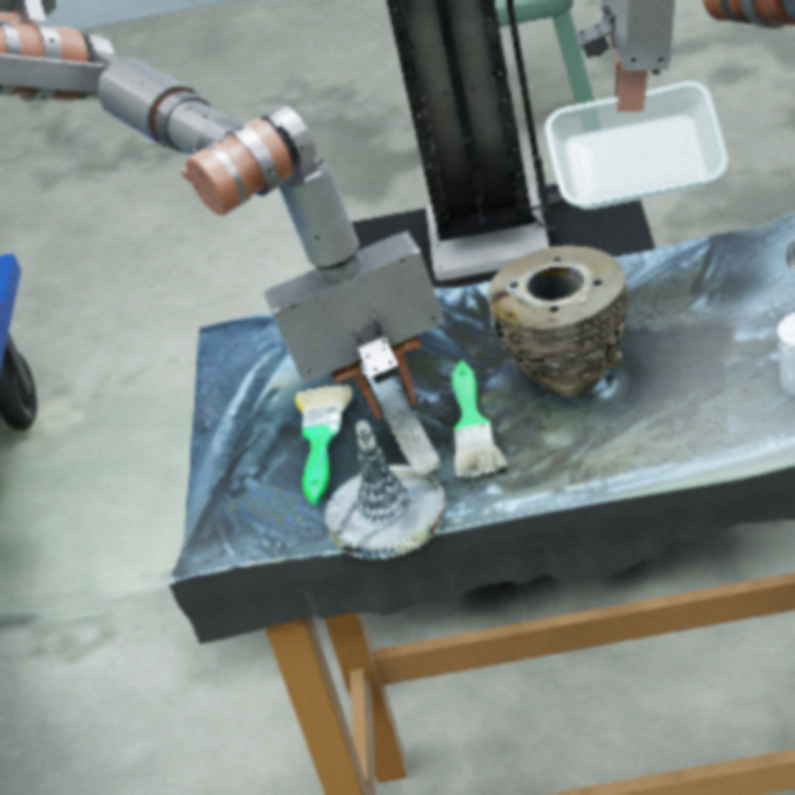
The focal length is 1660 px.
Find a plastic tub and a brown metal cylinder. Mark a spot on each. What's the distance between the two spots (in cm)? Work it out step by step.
Plastic tub: at (607, 174), depth ≈ 166.7 cm
Brown metal cylinder: at (560, 309), depth ≈ 155.5 cm
Offset in the image plane ≈ 14.9 cm
Depth offset = 166.7 − 155.5 = 11.2 cm
Total distance = √(offset in the image plane² + depth offset²) = √(14.9² + 11.2²) = 18.6 cm
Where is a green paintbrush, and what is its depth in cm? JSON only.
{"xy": [309, 402], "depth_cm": 166.7}
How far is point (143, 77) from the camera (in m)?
1.512
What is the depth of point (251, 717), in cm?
231.3
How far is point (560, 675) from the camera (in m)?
2.287
